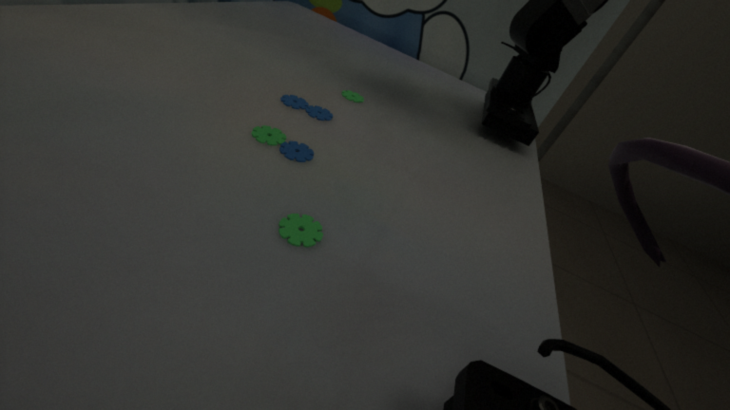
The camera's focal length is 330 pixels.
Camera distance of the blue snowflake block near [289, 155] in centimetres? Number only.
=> 31.2
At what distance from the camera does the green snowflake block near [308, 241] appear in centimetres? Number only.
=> 24.0
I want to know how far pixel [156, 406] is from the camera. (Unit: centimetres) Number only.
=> 14.4
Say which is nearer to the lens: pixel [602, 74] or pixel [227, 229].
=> pixel [227, 229]
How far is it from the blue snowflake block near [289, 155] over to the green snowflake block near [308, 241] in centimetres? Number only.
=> 10.7
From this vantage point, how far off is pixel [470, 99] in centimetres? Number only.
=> 66.6
